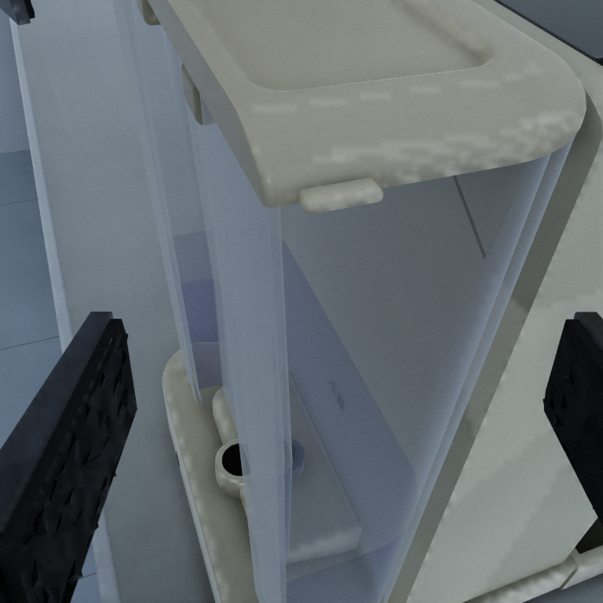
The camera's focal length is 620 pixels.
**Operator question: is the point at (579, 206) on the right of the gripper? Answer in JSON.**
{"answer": true}

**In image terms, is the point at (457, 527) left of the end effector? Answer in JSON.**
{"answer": false}

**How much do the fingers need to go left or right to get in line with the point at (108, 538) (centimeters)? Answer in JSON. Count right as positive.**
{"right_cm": -11.2}

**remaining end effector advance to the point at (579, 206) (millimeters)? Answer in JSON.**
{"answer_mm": 19}

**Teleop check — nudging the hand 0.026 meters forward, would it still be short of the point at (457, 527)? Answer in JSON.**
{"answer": true}

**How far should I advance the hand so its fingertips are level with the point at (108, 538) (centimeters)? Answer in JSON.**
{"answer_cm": 12.7}

